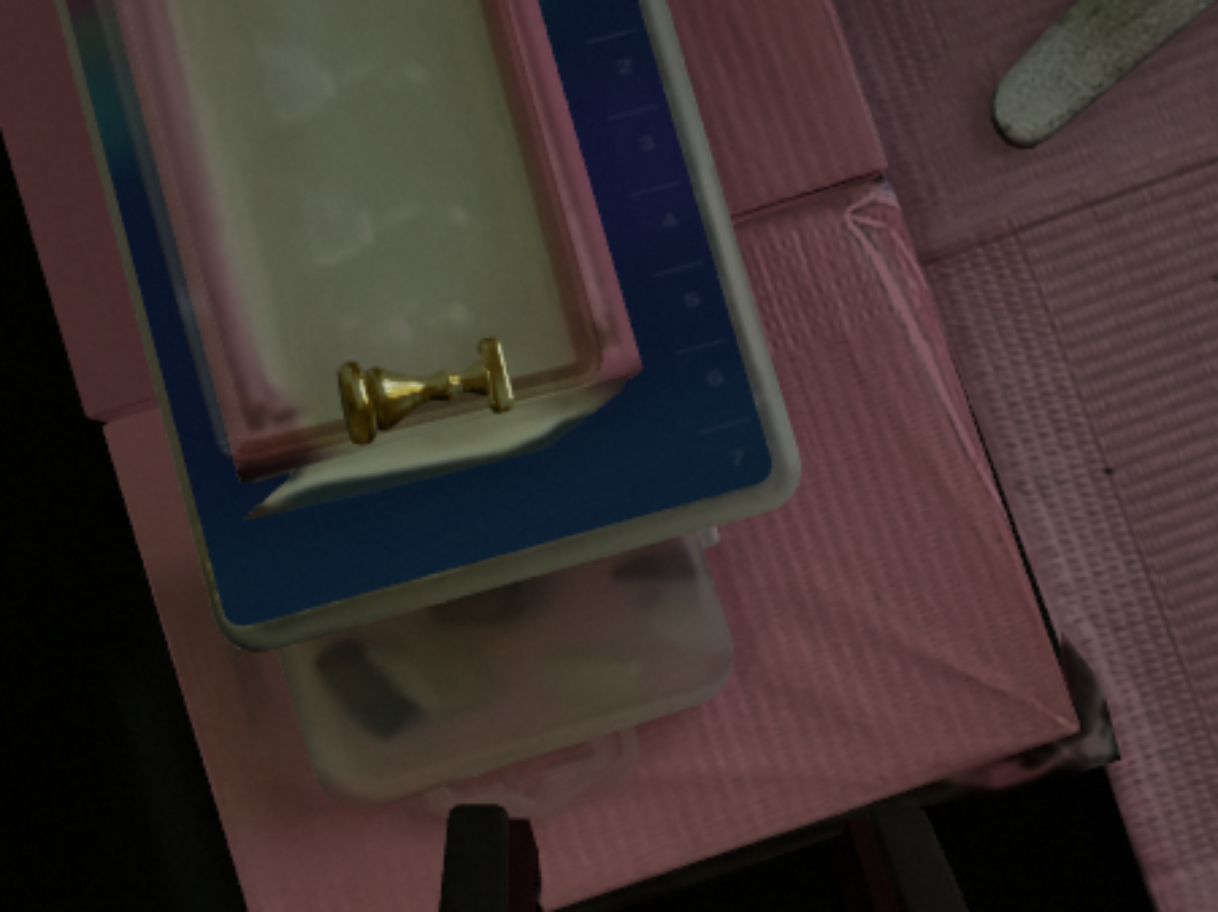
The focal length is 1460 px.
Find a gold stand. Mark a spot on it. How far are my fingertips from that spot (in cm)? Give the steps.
Where the fingertips would meet: at (682, 884), depth ≈ 13.9 cm
Gold stand: at (364, 412), depth ≈ 21.7 cm
Ahead = object depth - fingertip depth = 21.7 - 13.9 = 7.8 cm
Right of the fingertips ≈ -3.8 cm
Down from the fingertips ≈ -4.2 cm
Total distance = √(ahead² + right² + down²) = √(7.8² + (-3.8)² + (-4.2)²) = 9.6 cm
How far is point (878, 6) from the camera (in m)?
0.317
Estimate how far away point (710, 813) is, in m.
0.284
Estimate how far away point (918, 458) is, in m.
0.291
